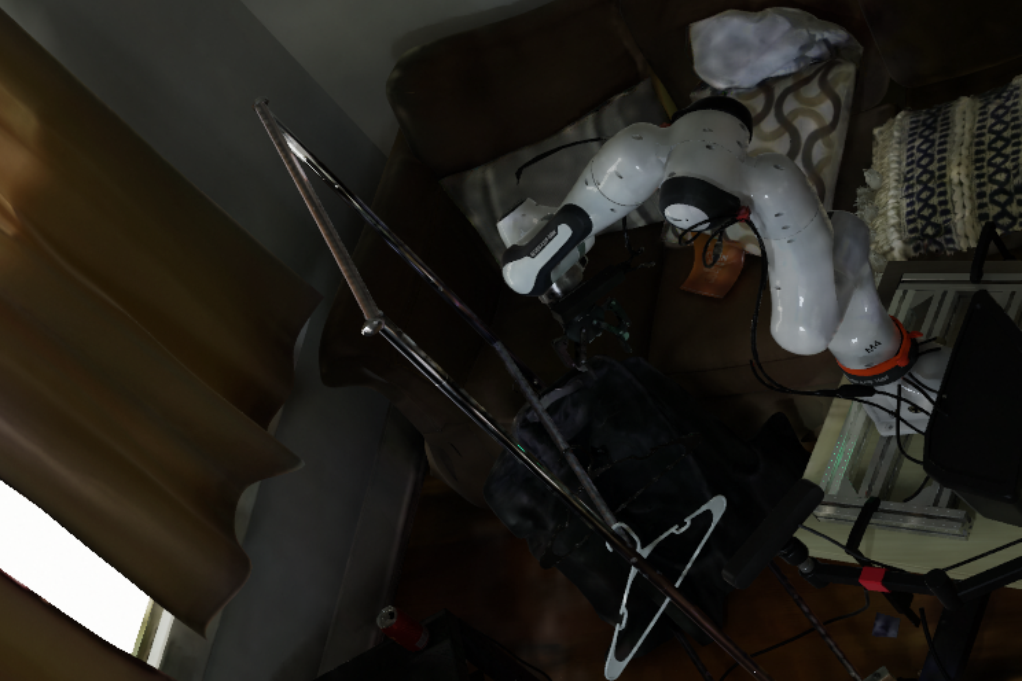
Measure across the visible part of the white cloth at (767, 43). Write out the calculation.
Physical span ≈ 35.6 cm
Opposite edges: (688, 58), (846, 29)
Span in pixels = √((846 − 688)² + (58 − 29)²) = 161 px
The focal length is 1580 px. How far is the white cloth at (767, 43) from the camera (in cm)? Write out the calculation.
Depth = focal length × physical span / span in pixels = 1580 × 35.6 / 161 = 349.4 cm
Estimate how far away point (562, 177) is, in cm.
391.5
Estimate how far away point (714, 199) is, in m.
2.34
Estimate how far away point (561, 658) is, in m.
3.93
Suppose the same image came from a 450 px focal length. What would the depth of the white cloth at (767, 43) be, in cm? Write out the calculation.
Depth = focal length × physical span / span in pixels = 450 × 35.6 / 161 = 99.5 cm
